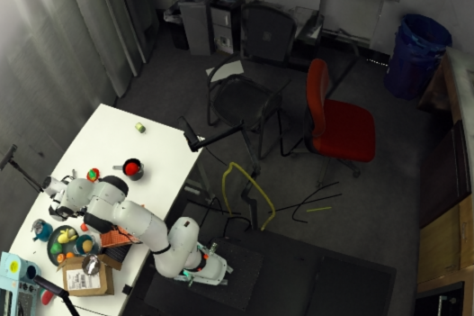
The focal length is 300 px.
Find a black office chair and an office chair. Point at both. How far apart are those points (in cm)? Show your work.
Black office chair: pixel (256, 106), depth ≈ 231.8 cm
Office chair: pixel (350, 121), depth ≈ 225.5 cm
Offset in the image plane ≈ 73.9 cm
Depth offset = 231.8 − 225.5 = 6.3 cm
Distance = √(offset in the image plane² + depth offset²) = √(73.9² + 6.3²) = 74.2 cm
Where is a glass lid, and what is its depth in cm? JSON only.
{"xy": [91, 263], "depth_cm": 119.3}
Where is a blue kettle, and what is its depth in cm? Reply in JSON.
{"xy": [48, 229], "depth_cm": 134.7}
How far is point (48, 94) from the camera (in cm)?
185.5
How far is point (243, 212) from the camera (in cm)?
233.7
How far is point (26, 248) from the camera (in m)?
1.306
